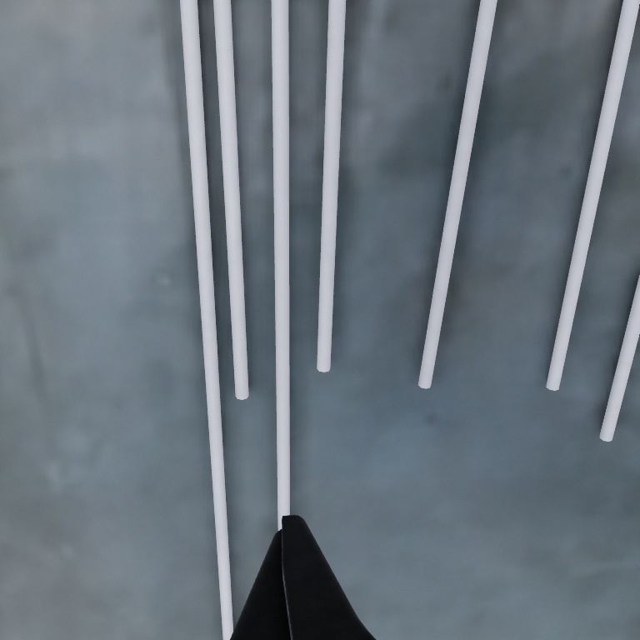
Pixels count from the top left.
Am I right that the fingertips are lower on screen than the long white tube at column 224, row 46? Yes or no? yes
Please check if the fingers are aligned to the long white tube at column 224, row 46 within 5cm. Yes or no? no
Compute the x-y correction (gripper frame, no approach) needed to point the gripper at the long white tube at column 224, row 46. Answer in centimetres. 0.8cm to the left, 7.5cm up
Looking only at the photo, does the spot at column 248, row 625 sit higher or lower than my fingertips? lower
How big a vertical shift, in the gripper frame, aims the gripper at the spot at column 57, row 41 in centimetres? 7.6cm up
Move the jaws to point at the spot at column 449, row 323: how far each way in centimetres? 3.1cm to the right, 2.7cm up
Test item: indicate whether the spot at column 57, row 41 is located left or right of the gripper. left
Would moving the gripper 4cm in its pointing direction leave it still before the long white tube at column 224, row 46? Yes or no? no
